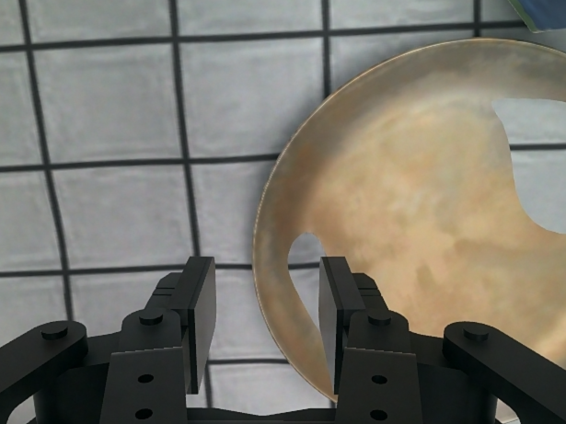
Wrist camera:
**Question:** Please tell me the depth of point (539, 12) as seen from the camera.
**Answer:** 157 millimetres.

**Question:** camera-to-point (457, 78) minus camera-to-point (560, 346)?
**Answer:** -27 millimetres.

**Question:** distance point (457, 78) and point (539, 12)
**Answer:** 28 millimetres.

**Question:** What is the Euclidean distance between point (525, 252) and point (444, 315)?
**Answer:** 35 millimetres.

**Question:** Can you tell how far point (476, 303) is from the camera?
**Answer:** 196 millimetres.

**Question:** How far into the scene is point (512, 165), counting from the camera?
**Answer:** 183 millimetres.

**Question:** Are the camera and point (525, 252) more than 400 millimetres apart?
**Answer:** No.

